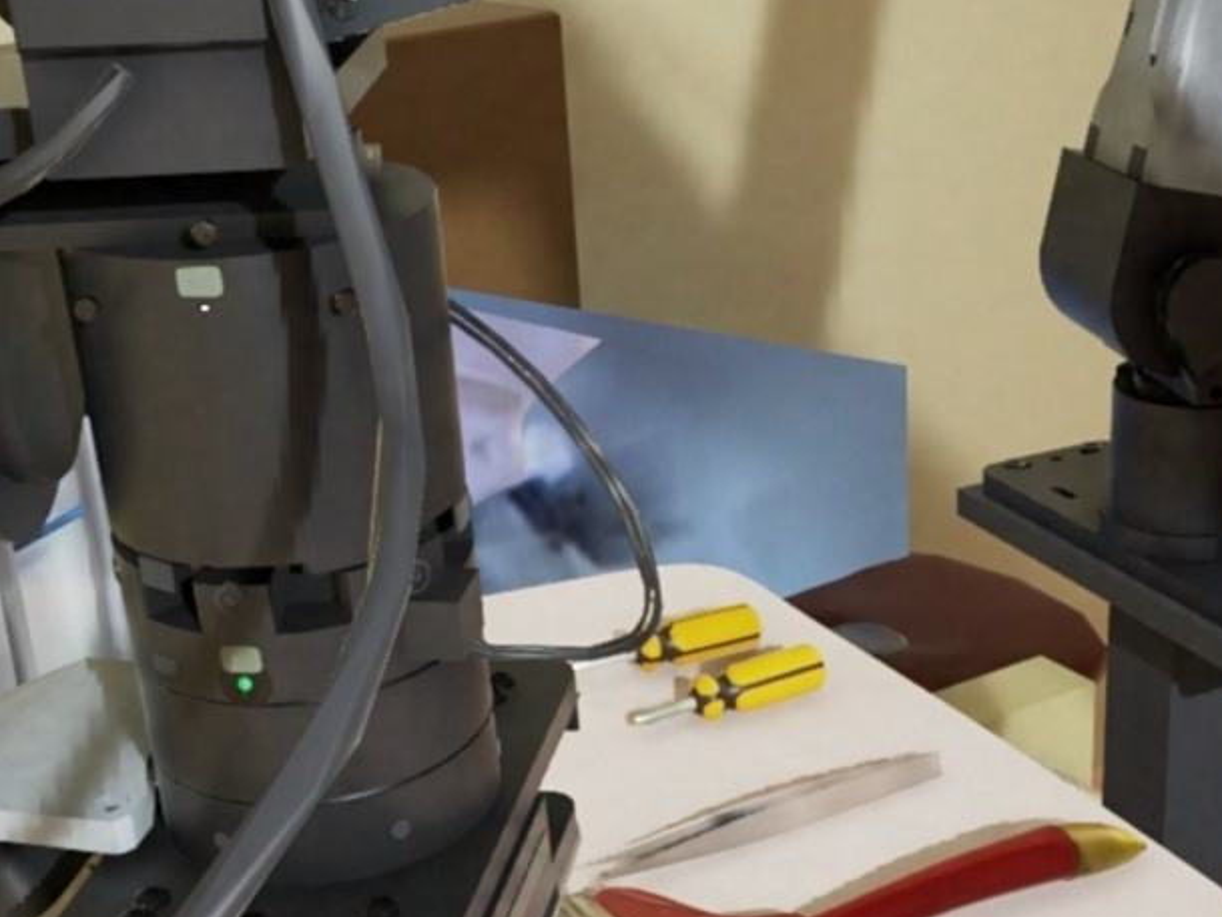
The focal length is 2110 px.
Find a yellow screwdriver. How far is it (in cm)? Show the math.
Position in the image: (767, 689)
Opposite edges: (634, 721), (824, 662)
Span in pixels = √((824 - 634)² + (721 - 662)²) = 199 px
Real span ≈ 7.1 cm
Distance = focal length × real span / span in pixels = 2110 × 7.1 / 199 = 75.3 cm
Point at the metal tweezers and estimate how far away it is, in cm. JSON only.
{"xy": [847, 797], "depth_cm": 66.4}
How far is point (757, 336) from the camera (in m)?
1.634
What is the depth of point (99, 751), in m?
0.362
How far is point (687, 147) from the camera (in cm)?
155.2
